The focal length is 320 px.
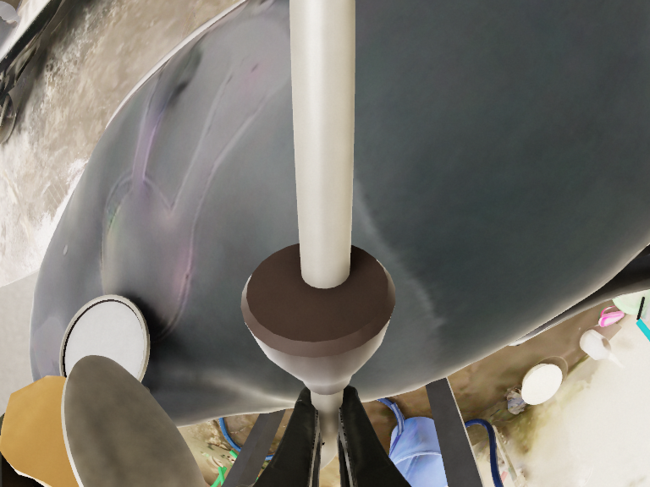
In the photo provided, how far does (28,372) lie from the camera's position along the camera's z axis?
0.424 m

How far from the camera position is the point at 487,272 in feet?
0.554

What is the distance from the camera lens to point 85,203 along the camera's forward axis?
238mm

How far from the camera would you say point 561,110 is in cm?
12.2

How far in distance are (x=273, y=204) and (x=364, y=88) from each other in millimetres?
74

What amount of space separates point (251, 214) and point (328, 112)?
0.135m

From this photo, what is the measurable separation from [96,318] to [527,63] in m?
0.364

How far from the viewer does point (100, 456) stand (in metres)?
0.062

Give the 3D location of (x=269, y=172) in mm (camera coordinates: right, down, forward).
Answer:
(-28, -37, 159)

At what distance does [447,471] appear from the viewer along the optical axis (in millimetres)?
340

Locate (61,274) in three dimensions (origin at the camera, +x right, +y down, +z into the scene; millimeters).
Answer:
(-295, 35, 271)

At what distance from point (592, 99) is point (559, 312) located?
0.497 feet

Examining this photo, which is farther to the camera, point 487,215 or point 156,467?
point 487,215

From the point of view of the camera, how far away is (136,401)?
0.100 metres

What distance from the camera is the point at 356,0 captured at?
14.0 centimetres

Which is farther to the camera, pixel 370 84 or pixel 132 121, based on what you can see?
pixel 132 121

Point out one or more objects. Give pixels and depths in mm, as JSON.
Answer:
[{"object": "dark brown tapered cup", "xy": [306, 349], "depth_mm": 46}, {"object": "white squeeze bottle", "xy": [603, 351], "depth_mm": 785}, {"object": "round white container", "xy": [540, 384], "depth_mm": 923}, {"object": "blue water hose", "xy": [496, 473], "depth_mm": 612}, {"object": "turquoise cylinder", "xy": [643, 315], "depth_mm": 714}]

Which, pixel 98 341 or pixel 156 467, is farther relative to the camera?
pixel 98 341
